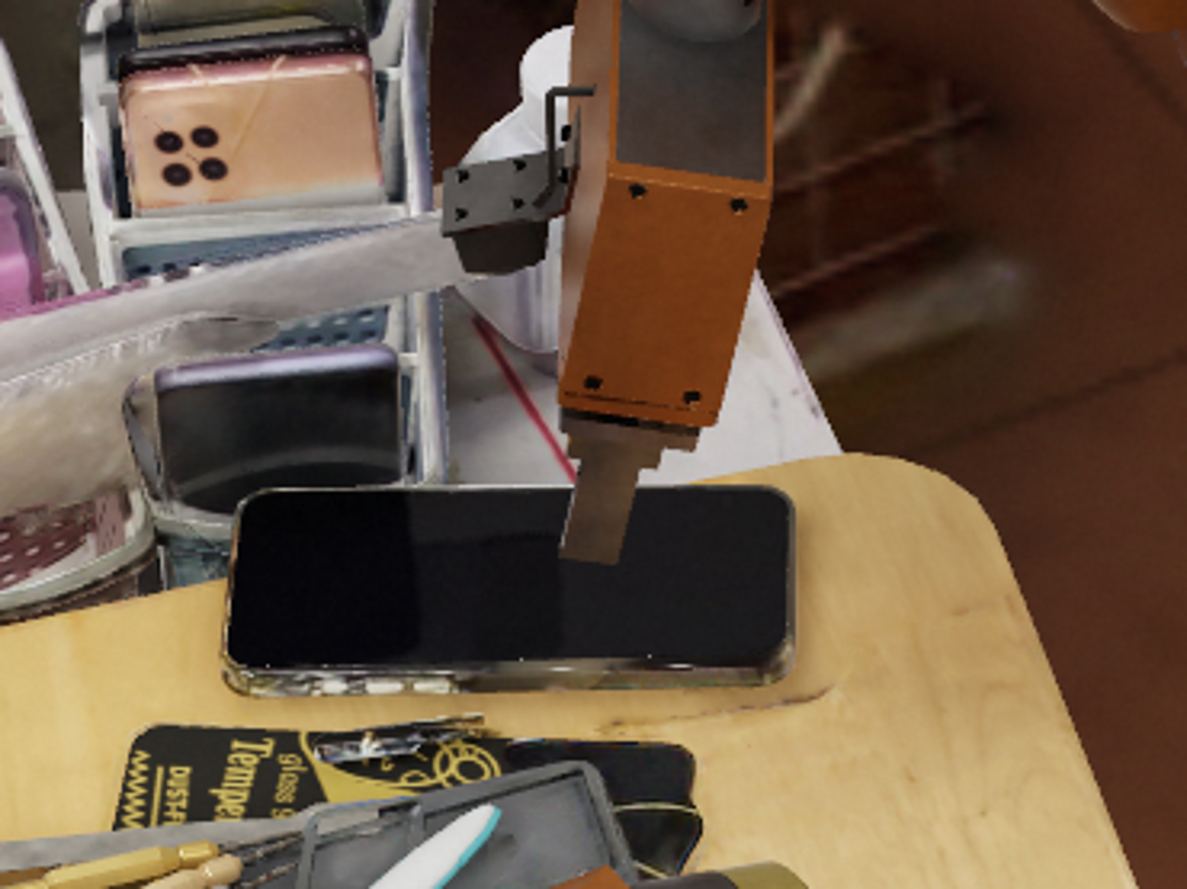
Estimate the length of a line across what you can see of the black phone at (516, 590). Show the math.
Physical size: about 16.6 cm
Edge pixels: (225, 594), (795, 587)
Size in the image = sqrt((795 - 225)^2 + (594 - 587)^2) = 570 px
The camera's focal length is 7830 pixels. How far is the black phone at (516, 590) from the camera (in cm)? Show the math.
Depth = focal length * physical size / size in the image = 7830 * 16.6 / 570 = 228.0 cm
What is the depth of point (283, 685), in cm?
225.1
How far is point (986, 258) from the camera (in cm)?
359.3
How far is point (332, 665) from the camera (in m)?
2.251
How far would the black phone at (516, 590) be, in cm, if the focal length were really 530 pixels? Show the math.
Depth = focal length * physical size / size in the image = 530 * 16.6 / 570 = 15.4 cm
